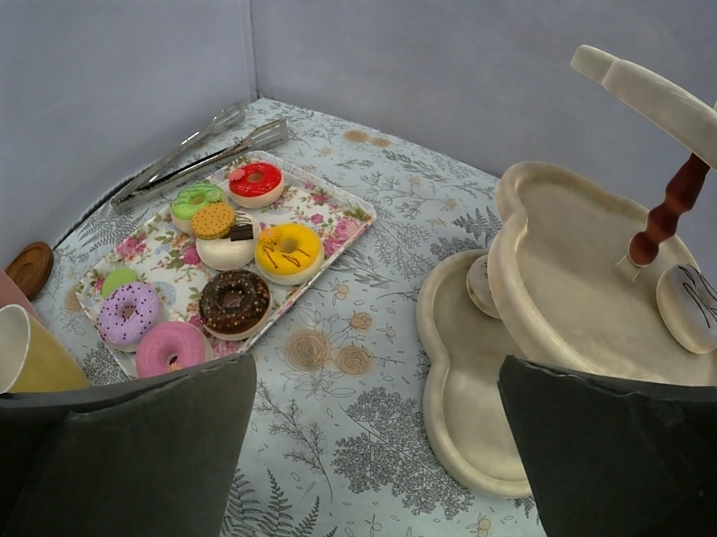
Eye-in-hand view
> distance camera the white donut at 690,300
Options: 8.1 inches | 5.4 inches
5.4 inches
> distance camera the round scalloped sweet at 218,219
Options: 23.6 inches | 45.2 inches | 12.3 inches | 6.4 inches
12.3 inches
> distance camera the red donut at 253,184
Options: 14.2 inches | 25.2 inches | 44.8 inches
14.2 inches
